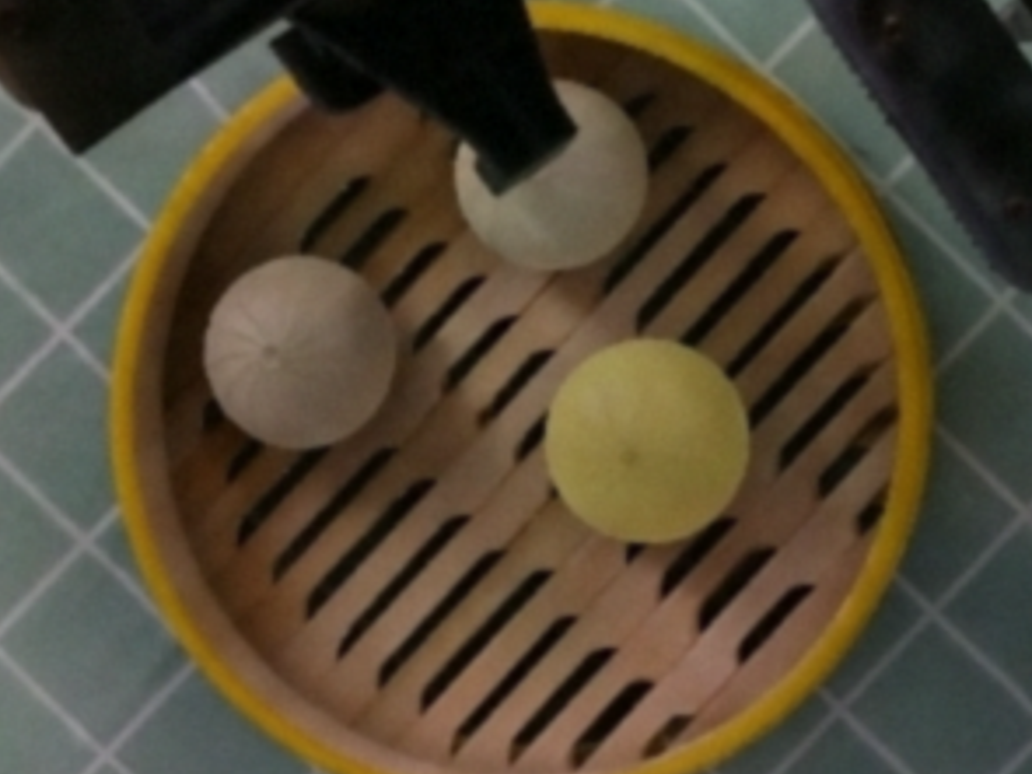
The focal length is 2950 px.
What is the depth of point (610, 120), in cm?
79.2
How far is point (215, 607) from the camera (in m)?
0.82
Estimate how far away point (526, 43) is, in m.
0.65
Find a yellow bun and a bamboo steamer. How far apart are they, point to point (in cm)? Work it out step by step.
Yellow bun: at (627, 408), depth ≈ 78.2 cm
Bamboo steamer: at (215, 232), depth ≈ 82.5 cm
Difference across the image ≈ 12.8 cm
Depth difference = 82.5 − 78.2 = 4.3 cm
Straight-line distance = √(difference across the image² + depth difference²) = √(12.8² + 4.3²) = 13.5 cm
